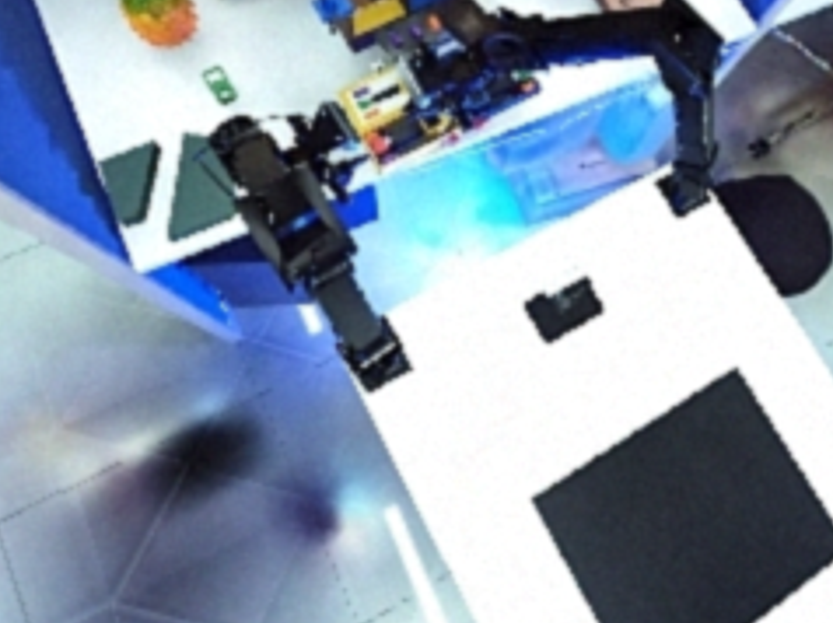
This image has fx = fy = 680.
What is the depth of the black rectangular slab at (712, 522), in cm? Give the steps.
True size ≈ 39.8 cm
Edges: (588, 602), (801, 465)
Size in pixels = √((801 − 588)² + (602 − 465)²) = 253 px
Distance from the camera = focal length × true size ÷ size in pixels = 680 × 39.8 ÷ 253 = 107.0 cm
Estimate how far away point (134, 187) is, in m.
1.055
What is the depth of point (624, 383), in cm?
111.2
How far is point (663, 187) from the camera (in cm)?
122.4
